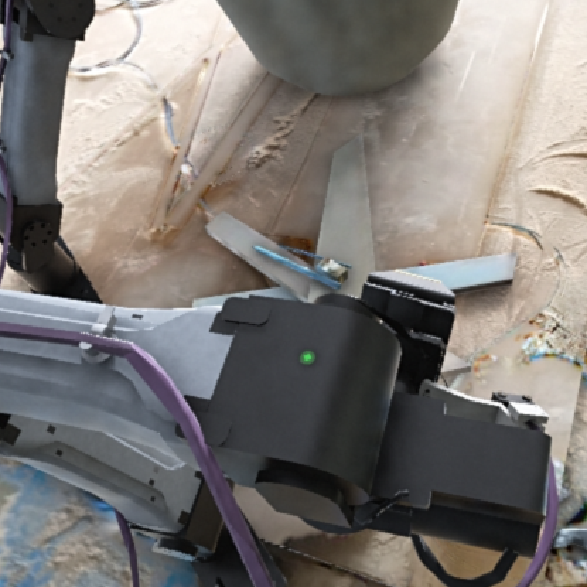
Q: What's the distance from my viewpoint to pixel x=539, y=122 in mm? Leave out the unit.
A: 890
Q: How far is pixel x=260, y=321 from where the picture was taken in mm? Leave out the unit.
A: 257
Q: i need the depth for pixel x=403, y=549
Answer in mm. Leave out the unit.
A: 620
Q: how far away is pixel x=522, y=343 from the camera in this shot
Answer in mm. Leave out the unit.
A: 711
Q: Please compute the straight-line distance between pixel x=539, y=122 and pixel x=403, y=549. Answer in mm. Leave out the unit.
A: 625
